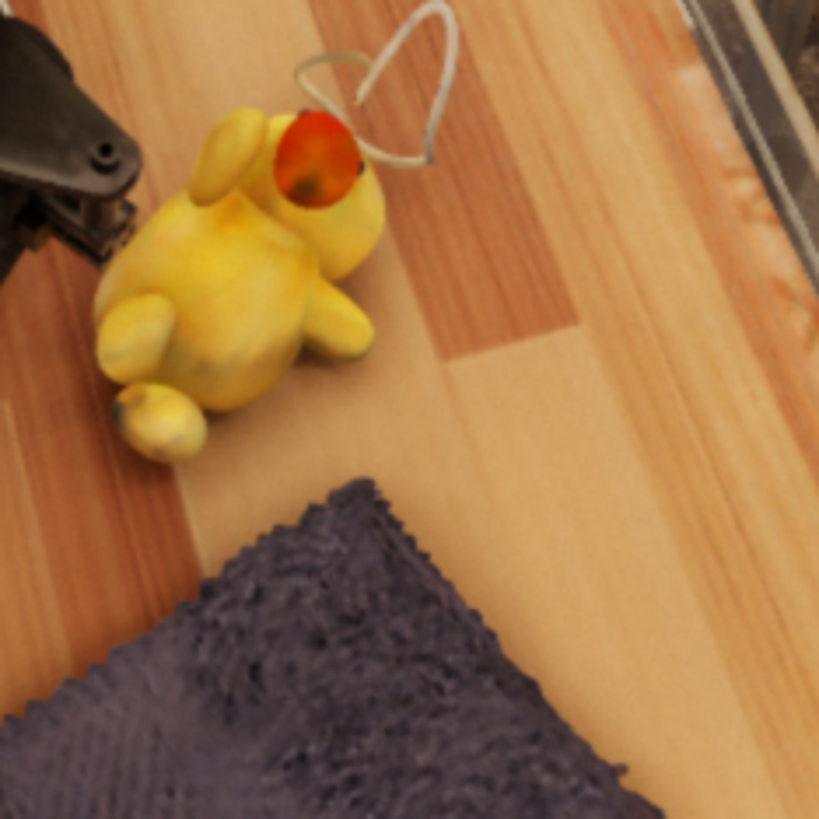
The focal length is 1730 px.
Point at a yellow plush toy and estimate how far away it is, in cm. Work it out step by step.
Location: (257, 215)
Endpoints: (137, 451), (454, 14)
Size in pixels = sqrt((454 - 137)^2 + (451 - 14)^2) = 540 px
Real size: about 10.4 cm
Depth = focal length * real size / size in pixels = 1730 * 10.4 / 540 = 33.3 cm
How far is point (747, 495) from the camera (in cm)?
33.7
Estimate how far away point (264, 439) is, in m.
0.355
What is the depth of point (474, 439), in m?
0.349
